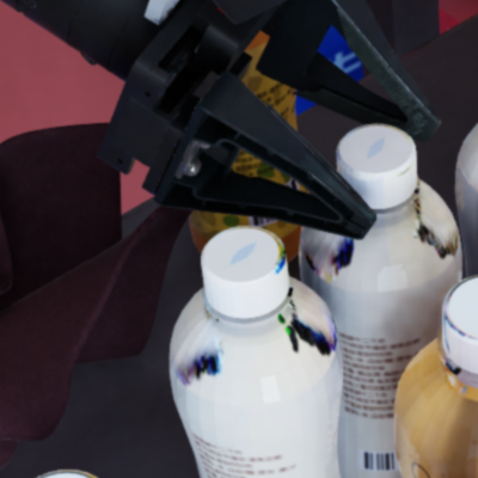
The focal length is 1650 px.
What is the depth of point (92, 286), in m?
0.712
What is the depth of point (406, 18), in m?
1.178
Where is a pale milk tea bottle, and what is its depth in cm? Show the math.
Position in the image: (286, 417)
Edge pixels: (197, 465), (336, 449)
Span in the image = sqrt((336 - 197)^2 + (465 - 449)^2) = 140 px
Real span: about 5.5 cm
Depth = focal length * real span / span in the image = 1650 * 5.5 / 140 = 64.8 cm
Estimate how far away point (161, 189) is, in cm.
61.9
